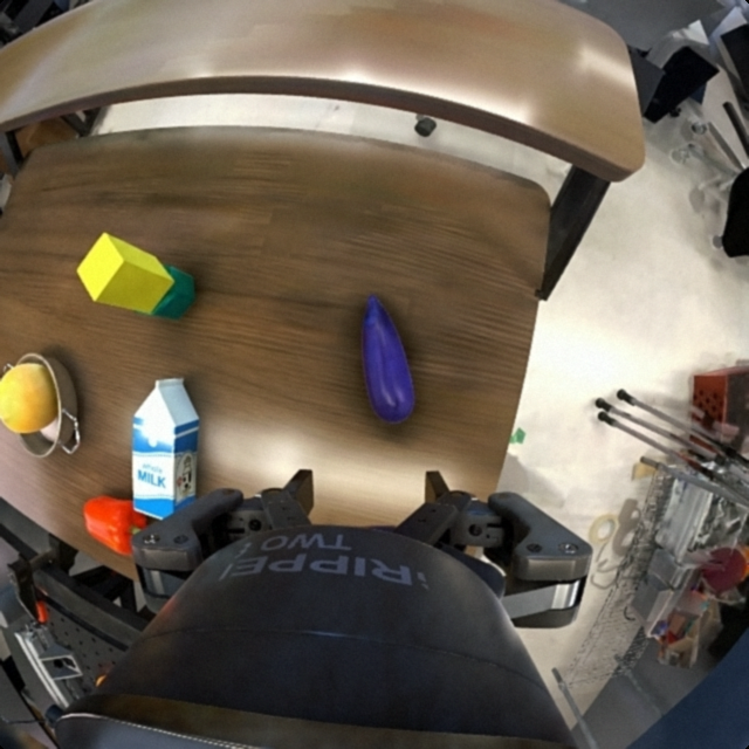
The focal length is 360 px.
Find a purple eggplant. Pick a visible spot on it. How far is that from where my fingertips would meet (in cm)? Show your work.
Where the fingertips would meet: at (368, 487), depth ≈ 19.1 cm
Purple eggplant: at (382, 377), depth ≈ 23.7 cm
Forward = object depth − fingertip depth = 23.7 − 19.1 = 4.6 cm
Right of the fingertips ≈ 0.8 cm
Down from the fingertips ≈ -5.9 cm
Straight-line distance = √(forward² + right² + down²) = √(4.6² + 0.8² + (-5.9)²) = 7.5 cm
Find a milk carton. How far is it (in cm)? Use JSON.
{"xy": [170, 446], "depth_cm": 22.7}
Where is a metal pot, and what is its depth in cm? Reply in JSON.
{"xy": [42, 442], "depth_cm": 25.9}
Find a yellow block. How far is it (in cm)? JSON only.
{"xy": [141, 276], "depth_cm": 18.5}
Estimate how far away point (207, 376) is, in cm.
26.5
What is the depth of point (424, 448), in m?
0.267
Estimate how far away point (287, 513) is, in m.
0.111
